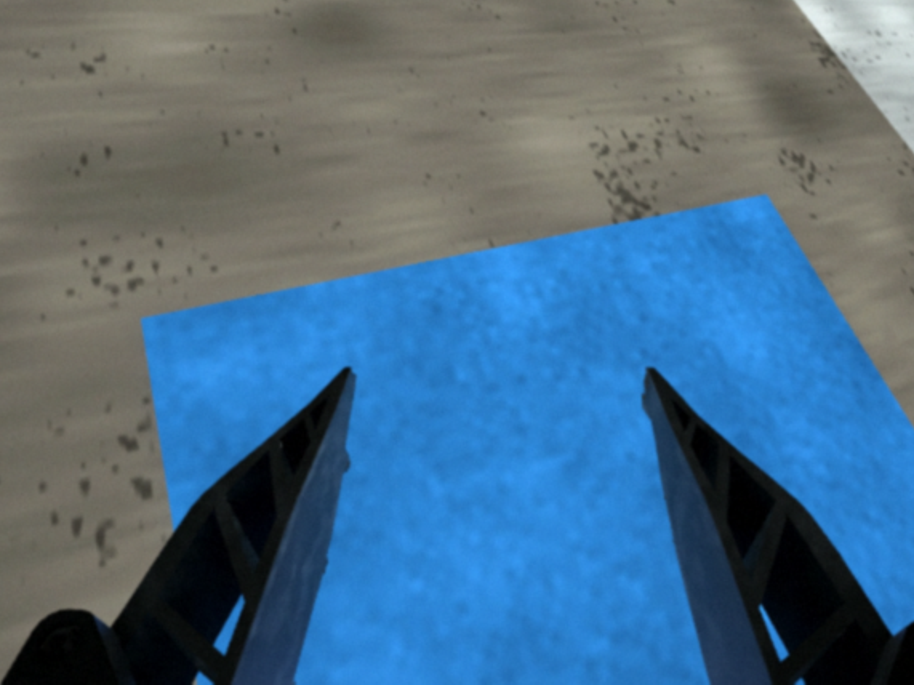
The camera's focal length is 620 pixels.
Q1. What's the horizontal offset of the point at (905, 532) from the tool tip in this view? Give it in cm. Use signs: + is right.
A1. 17.4

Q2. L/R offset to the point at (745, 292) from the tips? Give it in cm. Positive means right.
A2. 12.4

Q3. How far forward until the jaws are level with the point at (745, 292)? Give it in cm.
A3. 14.6

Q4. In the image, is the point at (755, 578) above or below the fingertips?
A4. below

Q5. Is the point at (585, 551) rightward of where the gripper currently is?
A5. yes

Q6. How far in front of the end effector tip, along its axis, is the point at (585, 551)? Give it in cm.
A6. 2.3

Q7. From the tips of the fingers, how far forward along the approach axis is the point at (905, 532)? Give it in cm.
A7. 4.5

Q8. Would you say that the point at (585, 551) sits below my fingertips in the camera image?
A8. yes

